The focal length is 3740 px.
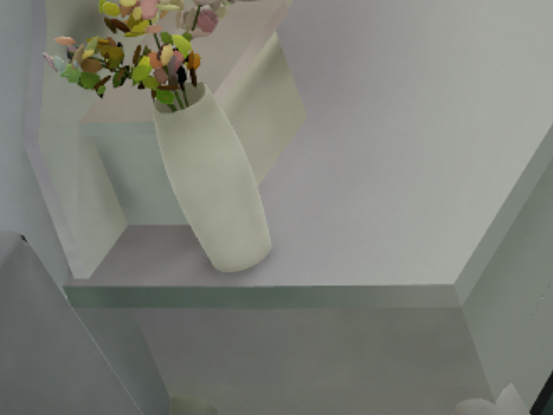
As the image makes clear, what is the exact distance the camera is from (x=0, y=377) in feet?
11.748

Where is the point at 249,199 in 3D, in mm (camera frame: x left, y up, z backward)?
(27, 8, -3686)

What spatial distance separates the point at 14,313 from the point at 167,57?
0.289 metres

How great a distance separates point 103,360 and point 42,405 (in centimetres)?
11.7

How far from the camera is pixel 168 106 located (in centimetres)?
364.9

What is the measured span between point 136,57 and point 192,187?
0.144 m

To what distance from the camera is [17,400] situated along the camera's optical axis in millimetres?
3594

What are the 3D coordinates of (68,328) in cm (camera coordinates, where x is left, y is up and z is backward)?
(20.5, -11.9, -368.1)

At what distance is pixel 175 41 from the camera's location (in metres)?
3.605

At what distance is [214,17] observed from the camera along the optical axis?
3627 millimetres

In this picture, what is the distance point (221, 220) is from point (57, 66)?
9.57 inches

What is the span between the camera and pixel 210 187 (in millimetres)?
3659

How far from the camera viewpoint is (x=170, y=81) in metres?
3.579

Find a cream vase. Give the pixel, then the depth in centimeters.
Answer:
(197, 148), 364.0 centimeters

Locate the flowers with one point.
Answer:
(199, 24)

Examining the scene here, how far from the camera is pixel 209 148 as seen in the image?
3.643 metres
